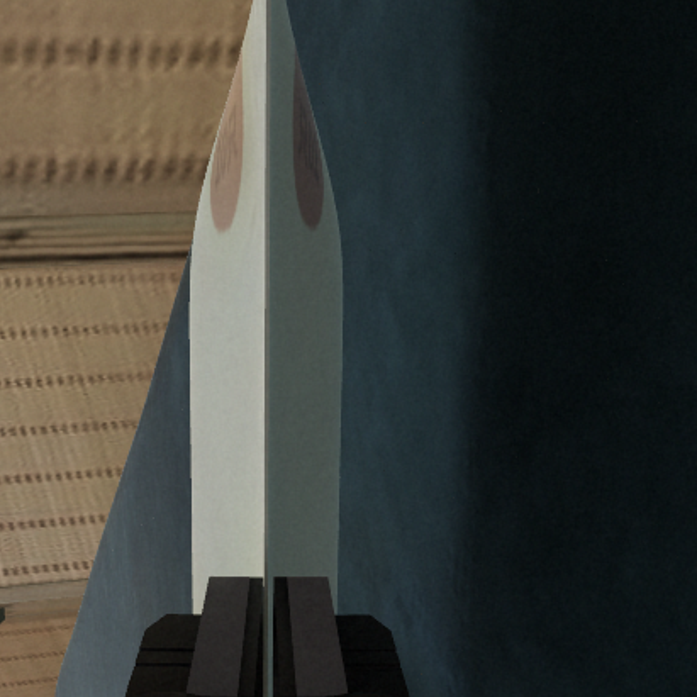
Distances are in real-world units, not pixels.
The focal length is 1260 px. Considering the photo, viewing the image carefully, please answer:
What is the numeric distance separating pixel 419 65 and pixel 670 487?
158 mm

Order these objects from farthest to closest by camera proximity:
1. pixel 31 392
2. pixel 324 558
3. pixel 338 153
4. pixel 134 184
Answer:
pixel 31 392
pixel 134 184
pixel 338 153
pixel 324 558

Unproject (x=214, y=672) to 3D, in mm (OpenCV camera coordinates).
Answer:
(-13, 32, 124)

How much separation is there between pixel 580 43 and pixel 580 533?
10.9cm

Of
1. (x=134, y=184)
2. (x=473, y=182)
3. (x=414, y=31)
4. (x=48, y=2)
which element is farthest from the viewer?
(x=134, y=184)

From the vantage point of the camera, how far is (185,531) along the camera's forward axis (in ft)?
2.252

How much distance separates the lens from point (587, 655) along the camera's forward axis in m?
0.290

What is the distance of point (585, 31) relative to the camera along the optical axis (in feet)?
0.917

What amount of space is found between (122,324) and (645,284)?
970 mm

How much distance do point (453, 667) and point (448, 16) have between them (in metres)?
0.181

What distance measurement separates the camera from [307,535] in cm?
18.7

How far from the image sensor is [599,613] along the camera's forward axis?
0.284 m

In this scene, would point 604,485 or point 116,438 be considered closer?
point 604,485

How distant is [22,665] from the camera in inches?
57.59

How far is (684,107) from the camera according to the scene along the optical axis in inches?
9.75

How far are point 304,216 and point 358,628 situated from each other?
57mm

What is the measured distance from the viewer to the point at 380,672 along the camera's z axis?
13.5 centimetres

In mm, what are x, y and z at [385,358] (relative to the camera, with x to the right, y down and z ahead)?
(12, 3, 397)

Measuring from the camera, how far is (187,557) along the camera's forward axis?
686 millimetres

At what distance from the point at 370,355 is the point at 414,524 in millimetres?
60

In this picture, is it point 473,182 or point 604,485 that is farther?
point 473,182

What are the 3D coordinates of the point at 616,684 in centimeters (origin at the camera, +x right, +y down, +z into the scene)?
(5.9, 7.4, 27.9)

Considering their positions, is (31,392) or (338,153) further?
(31,392)
